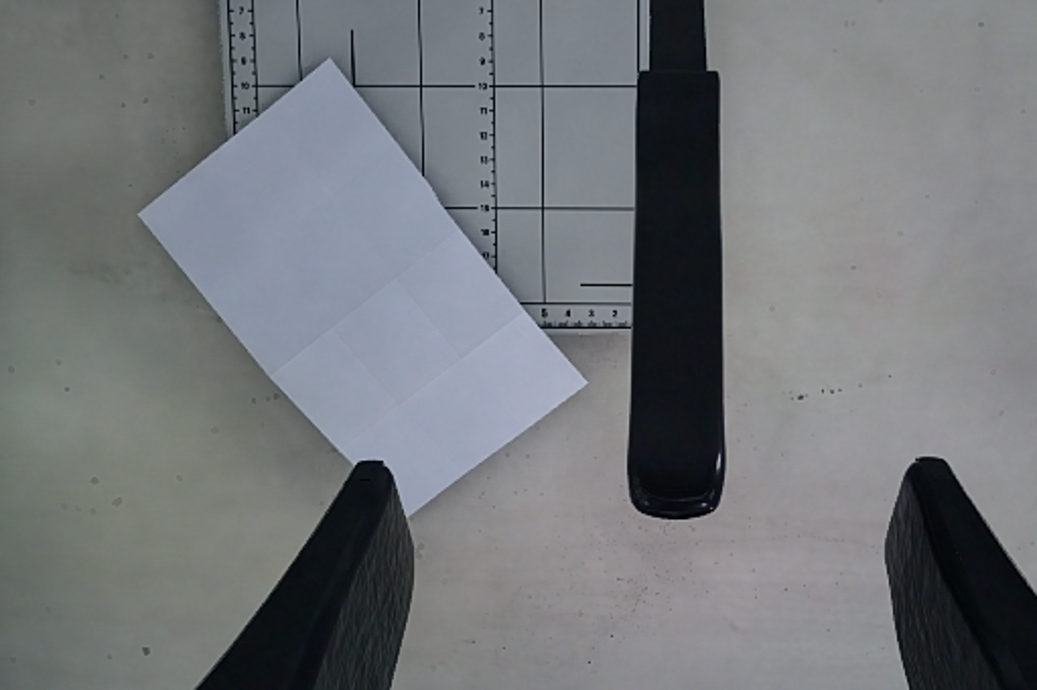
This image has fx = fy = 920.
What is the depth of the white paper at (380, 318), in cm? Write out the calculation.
True size ≈ 17.2 cm
Endpoints: (233, 136), (491, 454)
Size in pixels = √((491 - 233)² + (454 - 136)²) = 409 px
Distance from the camera = focal length × true size / size in pixels = 920 × 17.2 / 409 = 38.7 cm
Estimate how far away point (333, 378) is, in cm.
39.5
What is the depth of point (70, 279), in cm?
42.9
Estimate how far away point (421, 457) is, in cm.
40.8
